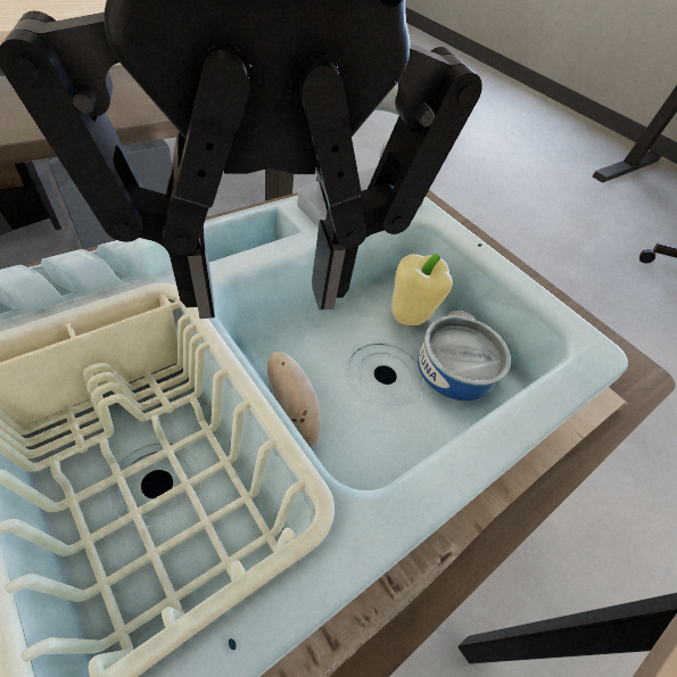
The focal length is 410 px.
- Which object lies further away from the lens, the yellow dish rack located at column 126, row 351 or the low can located at column 448, row 388?
- The low can
- With the spot at column 320, row 155 as zero, what's the depth of the yellow bell pepper located at column 420, row 272?
- 18.1 centimeters
- Say whether the spot at column 16, row 66 is located less than 20 centimeters from the camera that shot this.
- Yes
- Looking at this photo, what's the depth of the spot at column 42, row 373?
- 22.1 centimeters
- Which is closer to where the photo was taken from, the spot at column 115, row 193 or the spot at column 96, row 577?
- The spot at column 115, row 193
- Depth order question: does the spot at column 254, row 138 come after the spot at column 388, row 402 going away from the camera?
- No
- Taking depth into account, what's the distance between the low can located at column 448, row 388 and the spot at column 16, row 66?
- 27.5 centimeters
- Give the 3D distance separating the yellow bell pepper located at column 420, row 272 and the spot at column 388, row 402.
- 10.1 centimeters
